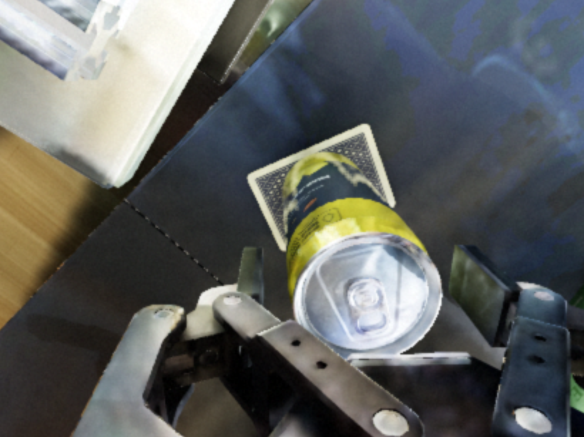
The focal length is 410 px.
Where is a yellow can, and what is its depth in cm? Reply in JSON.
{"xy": [362, 242], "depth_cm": 14.0}
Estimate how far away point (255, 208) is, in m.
0.287
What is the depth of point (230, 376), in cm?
11.9
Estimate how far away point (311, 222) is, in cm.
16.2
